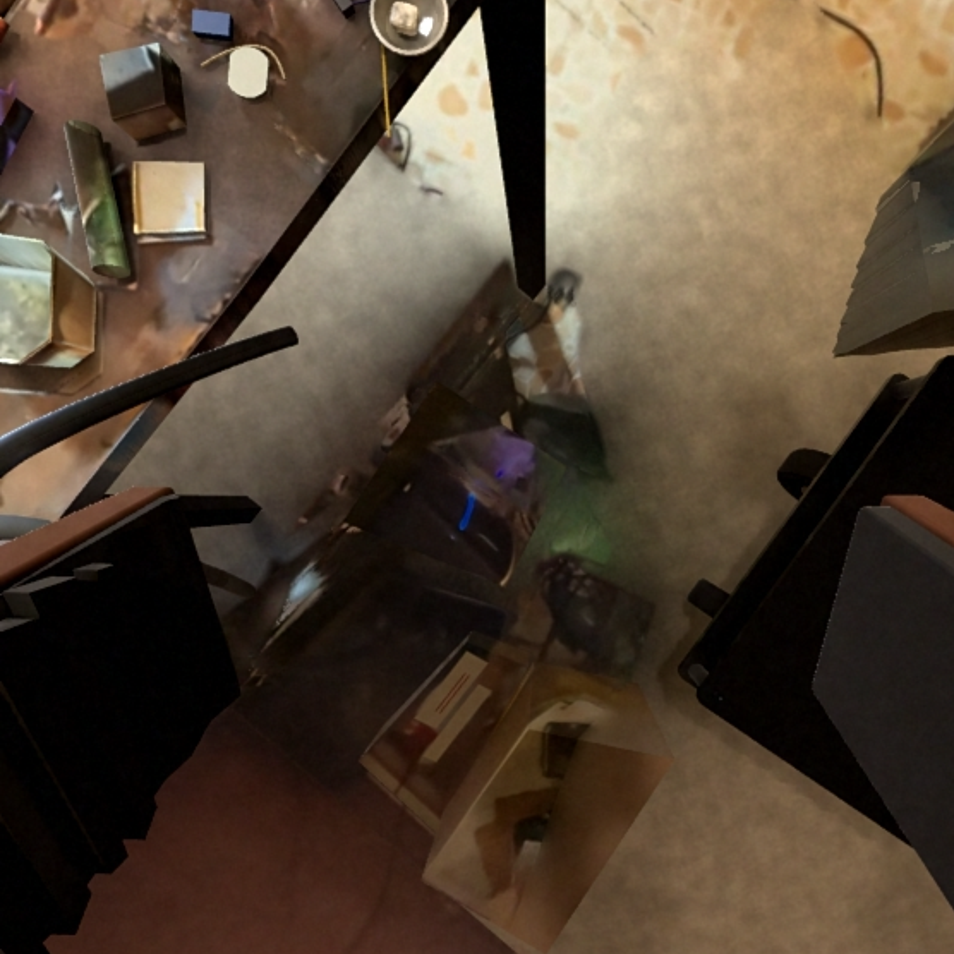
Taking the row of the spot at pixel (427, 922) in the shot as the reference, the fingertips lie above it.
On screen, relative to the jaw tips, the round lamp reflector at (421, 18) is higher.
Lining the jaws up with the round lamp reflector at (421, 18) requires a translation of 6.2 cm to the left and 15.2 cm up.
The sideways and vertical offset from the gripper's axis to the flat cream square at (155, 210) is 19.9 cm to the left and 6.7 cm up.
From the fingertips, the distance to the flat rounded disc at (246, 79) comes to 35.5 cm.
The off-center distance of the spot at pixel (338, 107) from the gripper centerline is 10.5 cm to the left.
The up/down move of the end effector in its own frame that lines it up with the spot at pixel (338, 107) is 11.3 cm up.
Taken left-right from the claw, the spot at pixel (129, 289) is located 21.6 cm to the left.
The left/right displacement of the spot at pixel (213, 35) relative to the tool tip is 16.4 cm to the left.
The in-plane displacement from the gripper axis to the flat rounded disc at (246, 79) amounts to 15.0 cm to the left and 12.5 cm up.
